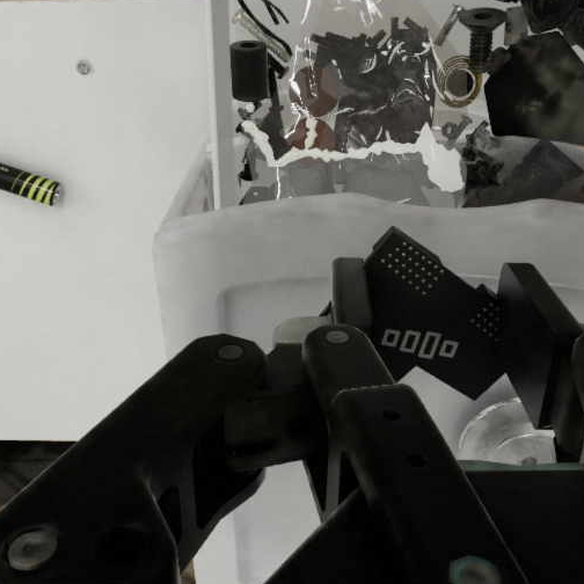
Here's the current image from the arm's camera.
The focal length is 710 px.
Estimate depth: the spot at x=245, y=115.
9.8 inches
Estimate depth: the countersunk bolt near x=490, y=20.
8.8 inches
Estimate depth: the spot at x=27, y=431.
19.9 inches
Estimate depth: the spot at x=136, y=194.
15.8 inches
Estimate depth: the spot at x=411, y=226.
8.1 inches
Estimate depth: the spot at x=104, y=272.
17.0 inches
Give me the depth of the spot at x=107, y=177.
15.6 inches
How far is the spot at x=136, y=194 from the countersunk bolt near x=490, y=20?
9.3 inches
